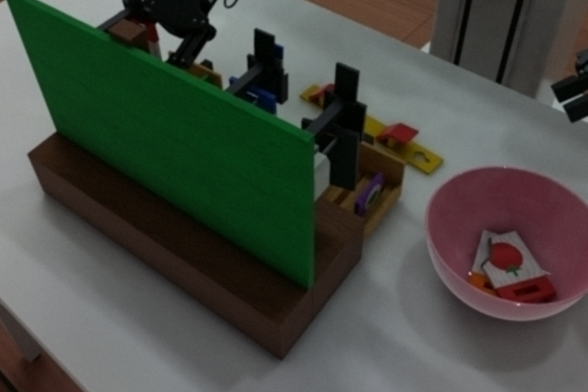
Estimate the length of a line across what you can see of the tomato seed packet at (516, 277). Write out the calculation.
Physical span ~ 7.0 cm
Edges: (489, 238), (532, 301)
Span in pixels = sqrt((532 - 489)**2 + (301 - 238)**2) = 76 px
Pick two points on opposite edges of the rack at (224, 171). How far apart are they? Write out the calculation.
Physical span ~ 38.9 cm
Edges: (16, 27), (354, 267)
Span in pixels = sqrt((354 - 16)**2 + (267 - 27)**2) = 415 px
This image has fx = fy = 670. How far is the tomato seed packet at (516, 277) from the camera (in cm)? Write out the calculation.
Depth = focal length * physical span / span in pixels = 670 * 7.0 / 76 = 61.7 cm
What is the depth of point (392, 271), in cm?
65.4
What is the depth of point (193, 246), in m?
0.62
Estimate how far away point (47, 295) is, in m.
0.67
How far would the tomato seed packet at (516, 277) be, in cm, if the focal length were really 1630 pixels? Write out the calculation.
Depth = focal length * physical span / span in pixels = 1630 * 7.0 / 76 = 150.1 cm
